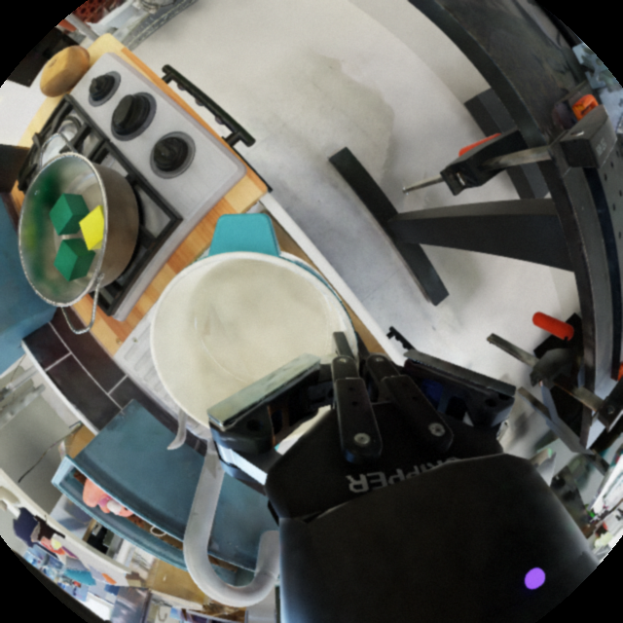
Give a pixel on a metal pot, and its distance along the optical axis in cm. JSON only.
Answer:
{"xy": [117, 232], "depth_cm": 15.9}

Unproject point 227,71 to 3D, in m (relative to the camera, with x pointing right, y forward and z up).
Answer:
(-0.288, 0.606, 0.820)

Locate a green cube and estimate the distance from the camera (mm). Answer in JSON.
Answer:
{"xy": [73, 211], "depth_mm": 159}

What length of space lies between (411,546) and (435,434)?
1.97 inches

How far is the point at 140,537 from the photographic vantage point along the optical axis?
16.6 centimetres

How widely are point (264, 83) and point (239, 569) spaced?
1167mm

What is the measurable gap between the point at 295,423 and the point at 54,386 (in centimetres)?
26.3

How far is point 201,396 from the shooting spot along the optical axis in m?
0.172

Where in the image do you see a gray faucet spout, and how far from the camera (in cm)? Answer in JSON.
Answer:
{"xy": [221, 592], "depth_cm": 10.7}

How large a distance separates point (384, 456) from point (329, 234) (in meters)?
0.788

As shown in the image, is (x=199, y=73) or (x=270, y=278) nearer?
(x=270, y=278)

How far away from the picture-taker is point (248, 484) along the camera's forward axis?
317 mm

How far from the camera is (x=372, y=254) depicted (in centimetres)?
83.1

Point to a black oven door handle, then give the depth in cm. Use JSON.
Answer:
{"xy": [234, 127], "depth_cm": 25.7}

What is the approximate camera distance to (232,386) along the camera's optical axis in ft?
0.664

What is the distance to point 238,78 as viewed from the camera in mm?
620

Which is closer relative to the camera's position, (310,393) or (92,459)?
(310,393)

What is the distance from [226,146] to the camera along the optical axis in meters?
0.216

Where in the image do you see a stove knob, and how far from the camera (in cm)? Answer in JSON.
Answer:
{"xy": [167, 147], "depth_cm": 18.3}

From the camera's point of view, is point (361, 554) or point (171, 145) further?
point (171, 145)

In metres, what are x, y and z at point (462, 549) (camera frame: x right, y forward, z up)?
(0.022, 0.023, -0.035)

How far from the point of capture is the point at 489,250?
36.4 cm
